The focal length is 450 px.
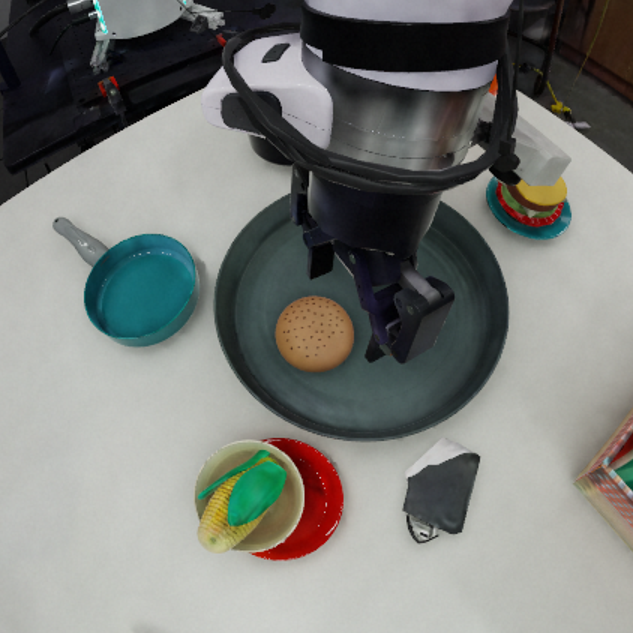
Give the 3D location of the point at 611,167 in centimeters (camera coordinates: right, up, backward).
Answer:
(38.6, 18.3, -47.5)

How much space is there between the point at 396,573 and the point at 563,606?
0.471 ft

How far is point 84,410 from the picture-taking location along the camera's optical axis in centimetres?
36.5

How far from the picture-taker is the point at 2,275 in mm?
434

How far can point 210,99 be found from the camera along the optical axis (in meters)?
0.183

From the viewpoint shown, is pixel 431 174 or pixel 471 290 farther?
pixel 471 290

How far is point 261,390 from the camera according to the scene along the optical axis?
34.8 cm

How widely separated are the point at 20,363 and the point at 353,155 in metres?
0.394

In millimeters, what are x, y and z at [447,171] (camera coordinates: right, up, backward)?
(44, 48, -141)

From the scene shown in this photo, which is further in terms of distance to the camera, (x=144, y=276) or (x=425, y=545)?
(x=144, y=276)

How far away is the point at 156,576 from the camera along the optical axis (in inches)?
11.89

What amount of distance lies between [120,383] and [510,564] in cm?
36.0

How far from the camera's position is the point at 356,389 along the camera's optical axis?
1.183 feet

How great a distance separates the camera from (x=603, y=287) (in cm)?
39.9

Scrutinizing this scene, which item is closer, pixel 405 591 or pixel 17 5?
pixel 405 591

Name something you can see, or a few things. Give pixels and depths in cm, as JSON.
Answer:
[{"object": "toy burger top bun", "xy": [314, 318], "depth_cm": 36.6}, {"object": "small teal pan", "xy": [129, 296], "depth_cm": 41.4}]

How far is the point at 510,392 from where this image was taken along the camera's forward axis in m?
0.360

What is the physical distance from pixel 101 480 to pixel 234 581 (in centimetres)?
13.8
